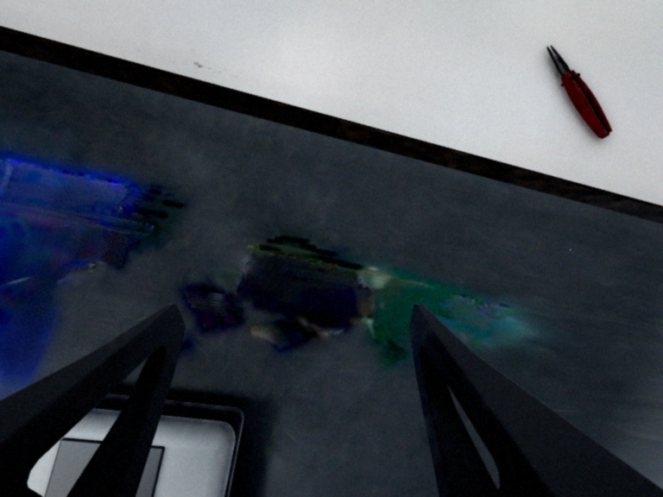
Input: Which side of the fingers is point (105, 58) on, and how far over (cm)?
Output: Left: 14.3cm.
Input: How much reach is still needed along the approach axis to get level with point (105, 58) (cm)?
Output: ~16.8cm.
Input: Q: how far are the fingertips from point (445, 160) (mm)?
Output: ~208mm.
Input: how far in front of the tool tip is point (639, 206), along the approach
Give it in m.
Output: ~0.167m.
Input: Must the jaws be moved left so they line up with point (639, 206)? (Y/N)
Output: N.
